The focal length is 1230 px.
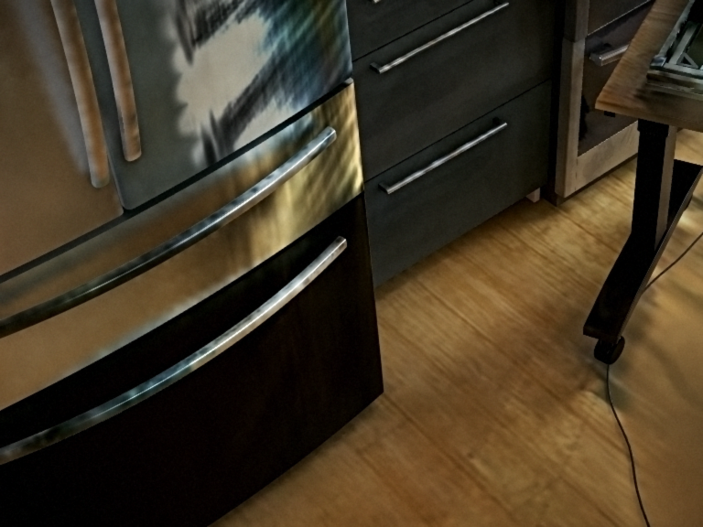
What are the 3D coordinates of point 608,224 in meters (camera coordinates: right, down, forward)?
(0.618, -0.094, 2.970)

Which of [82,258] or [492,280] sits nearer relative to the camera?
[82,258]

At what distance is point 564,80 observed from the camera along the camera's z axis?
2.750 m

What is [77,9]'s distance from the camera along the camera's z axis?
159.2cm

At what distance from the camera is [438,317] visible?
279.5cm

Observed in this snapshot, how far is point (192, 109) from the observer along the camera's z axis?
1808 mm

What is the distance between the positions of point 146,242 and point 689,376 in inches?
50.95

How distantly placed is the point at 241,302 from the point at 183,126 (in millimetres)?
403

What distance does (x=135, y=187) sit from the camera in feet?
5.954

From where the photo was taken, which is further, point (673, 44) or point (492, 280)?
point (492, 280)

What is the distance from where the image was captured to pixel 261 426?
7.673ft

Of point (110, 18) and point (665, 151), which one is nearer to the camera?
point (110, 18)

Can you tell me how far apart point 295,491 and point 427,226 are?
2.232 feet

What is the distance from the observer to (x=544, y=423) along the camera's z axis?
8.406 feet

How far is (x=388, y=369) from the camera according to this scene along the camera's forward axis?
2.698 metres

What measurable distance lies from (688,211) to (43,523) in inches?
66.76

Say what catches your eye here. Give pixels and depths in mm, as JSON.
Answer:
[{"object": "counter drawer", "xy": [459, 186], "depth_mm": 2771}]

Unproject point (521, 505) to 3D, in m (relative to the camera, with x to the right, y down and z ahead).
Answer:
(0.333, 0.475, 2.424)
